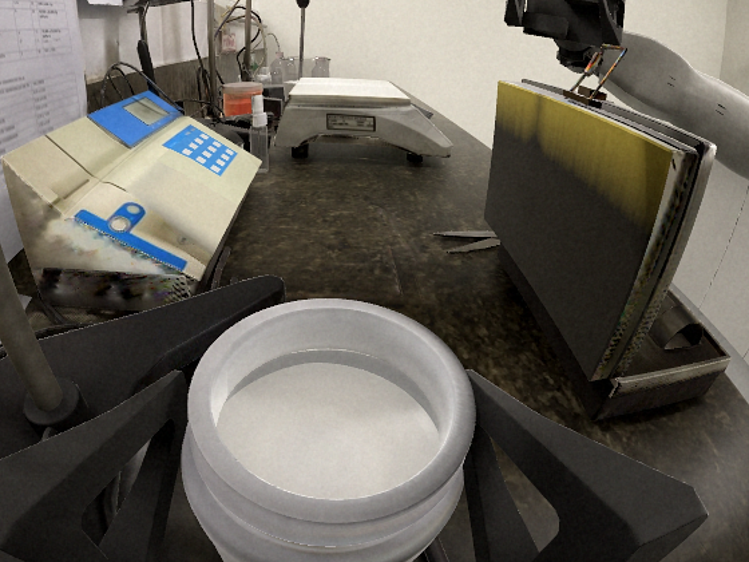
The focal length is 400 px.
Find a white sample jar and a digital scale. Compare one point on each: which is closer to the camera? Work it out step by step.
White sample jar: pixel (313, 387), depth: about 14.4 cm
Digital scale: pixel (392, 123), depth: about 58.1 cm
Depths: 14.4 < 58.1
Answer: white sample jar
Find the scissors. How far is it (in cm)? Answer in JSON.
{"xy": [478, 234], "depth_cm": 40.0}
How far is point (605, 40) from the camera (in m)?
0.297
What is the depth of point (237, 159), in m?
0.471
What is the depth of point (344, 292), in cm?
31.9
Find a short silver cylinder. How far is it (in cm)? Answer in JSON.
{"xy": [674, 316], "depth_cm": 20.2}
